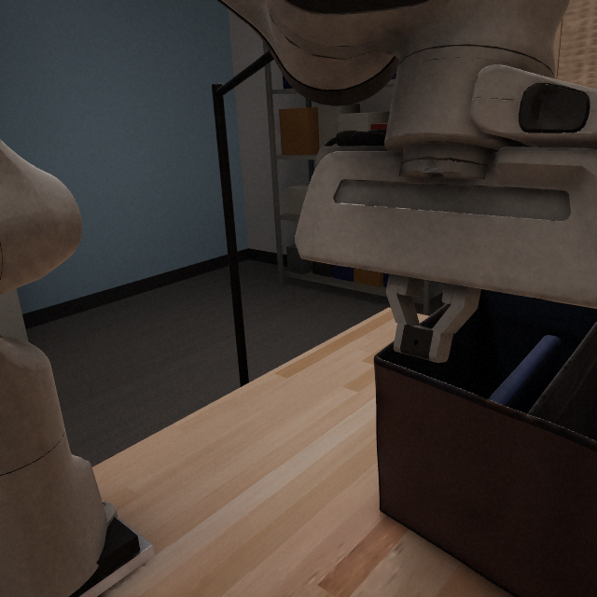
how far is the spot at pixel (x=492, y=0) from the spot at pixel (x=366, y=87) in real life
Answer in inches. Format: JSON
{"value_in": 5.1}
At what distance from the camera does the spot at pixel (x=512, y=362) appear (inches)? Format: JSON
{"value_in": 32.2}
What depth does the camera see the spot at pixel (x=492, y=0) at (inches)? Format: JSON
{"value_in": 11.0}
